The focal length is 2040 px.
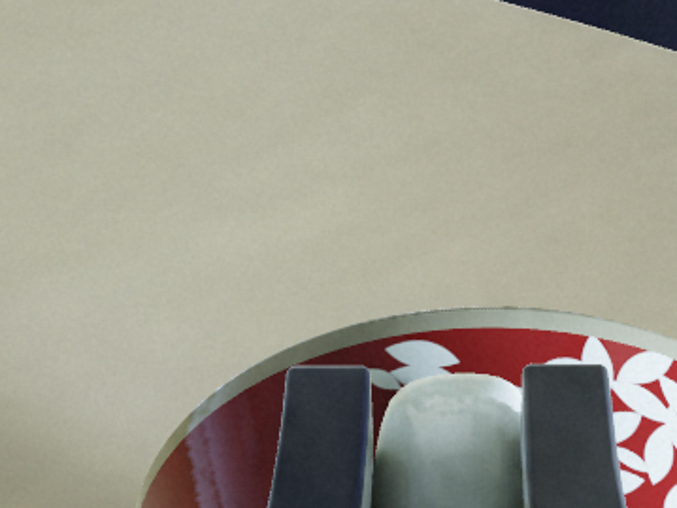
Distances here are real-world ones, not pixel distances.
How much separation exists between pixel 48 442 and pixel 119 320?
0.032 meters

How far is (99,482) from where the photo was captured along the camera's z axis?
34.7 centimetres

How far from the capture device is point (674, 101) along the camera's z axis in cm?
42.1

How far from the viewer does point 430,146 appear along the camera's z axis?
412 millimetres

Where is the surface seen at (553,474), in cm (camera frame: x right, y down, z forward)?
(1.6, 1.7, 15.5)

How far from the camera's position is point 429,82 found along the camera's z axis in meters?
0.428

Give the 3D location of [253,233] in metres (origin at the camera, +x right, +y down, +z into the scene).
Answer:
(-0.016, -0.004, 0.394)

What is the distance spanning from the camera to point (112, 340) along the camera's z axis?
1.224 ft

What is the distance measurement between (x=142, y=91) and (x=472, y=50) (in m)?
0.070

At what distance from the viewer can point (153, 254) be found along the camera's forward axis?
1.281ft

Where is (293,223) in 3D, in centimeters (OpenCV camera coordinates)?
(-0.9, -0.6, 39.6)

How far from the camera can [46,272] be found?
1.271ft

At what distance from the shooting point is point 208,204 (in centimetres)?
40.1

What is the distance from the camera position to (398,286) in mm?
381
